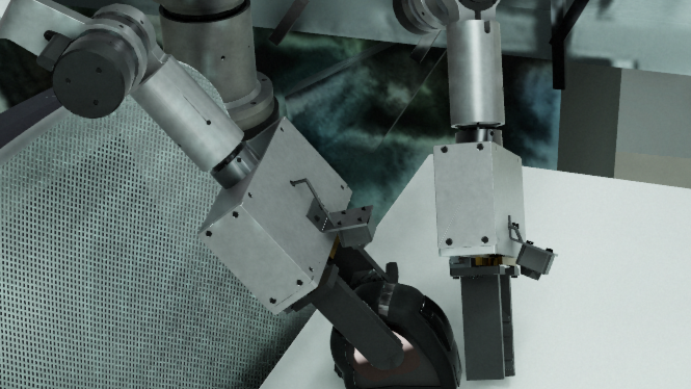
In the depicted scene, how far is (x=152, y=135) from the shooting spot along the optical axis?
127.1cm

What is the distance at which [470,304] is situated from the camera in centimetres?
118.6

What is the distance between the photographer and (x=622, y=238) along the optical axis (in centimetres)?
141.5

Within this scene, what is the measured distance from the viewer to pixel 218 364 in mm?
1258

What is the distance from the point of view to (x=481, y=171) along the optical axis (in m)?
1.147

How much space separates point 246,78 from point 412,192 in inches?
12.09

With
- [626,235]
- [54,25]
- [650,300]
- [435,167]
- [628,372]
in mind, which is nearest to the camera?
[54,25]

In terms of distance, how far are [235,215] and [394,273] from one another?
30.7 centimetres

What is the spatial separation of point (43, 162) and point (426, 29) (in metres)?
0.336

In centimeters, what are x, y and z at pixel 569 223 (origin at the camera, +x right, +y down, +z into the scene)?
(20.7, 2.6, 144.4)

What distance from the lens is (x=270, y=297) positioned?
112.5 centimetres

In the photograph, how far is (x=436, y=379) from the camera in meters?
1.194

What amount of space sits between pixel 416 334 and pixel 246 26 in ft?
2.050

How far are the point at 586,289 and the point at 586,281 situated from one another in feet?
0.044

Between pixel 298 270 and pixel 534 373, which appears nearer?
pixel 298 270

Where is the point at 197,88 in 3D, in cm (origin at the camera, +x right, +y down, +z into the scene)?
(-10.7, -7.6, 113.4)

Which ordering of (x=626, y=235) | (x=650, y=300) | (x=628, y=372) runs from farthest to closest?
(x=626, y=235)
(x=650, y=300)
(x=628, y=372)

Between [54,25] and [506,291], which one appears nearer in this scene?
[54,25]

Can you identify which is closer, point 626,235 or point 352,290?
point 352,290

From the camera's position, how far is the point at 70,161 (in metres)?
1.174

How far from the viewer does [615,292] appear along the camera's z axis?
1.338 metres

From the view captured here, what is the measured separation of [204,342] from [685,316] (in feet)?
1.306

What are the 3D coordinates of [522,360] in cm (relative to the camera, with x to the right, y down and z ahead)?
(14.2, 13.3, 125.8)
